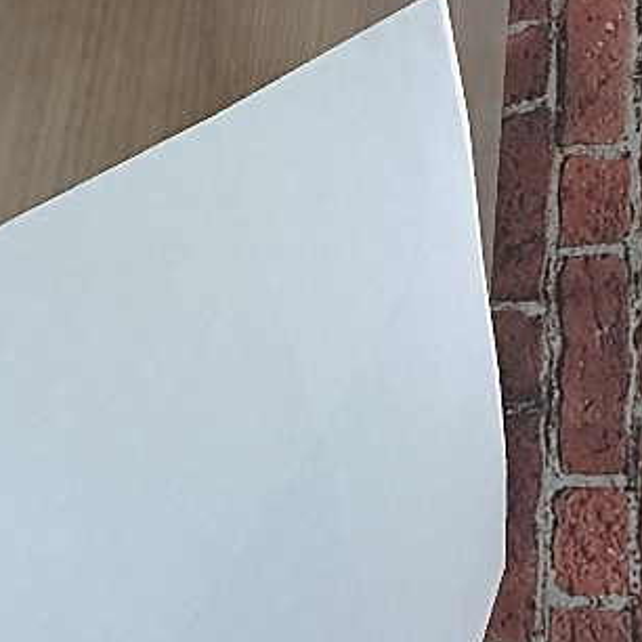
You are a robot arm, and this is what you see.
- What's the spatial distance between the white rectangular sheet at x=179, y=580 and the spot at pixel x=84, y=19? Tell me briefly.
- Somewhere around 16.8 cm.
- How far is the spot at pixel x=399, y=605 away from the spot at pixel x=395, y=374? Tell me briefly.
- roughly 5.3 cm
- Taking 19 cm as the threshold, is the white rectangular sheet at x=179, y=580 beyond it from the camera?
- No
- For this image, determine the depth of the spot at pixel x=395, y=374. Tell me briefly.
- Somewhere near 18.1 cm.
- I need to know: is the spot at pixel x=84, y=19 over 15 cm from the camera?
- Yes
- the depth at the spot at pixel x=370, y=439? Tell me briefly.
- Estimated at 16.4 cm.
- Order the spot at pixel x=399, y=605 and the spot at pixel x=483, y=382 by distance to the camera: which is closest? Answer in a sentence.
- I'd say the spot at pixel x=399, y=605.
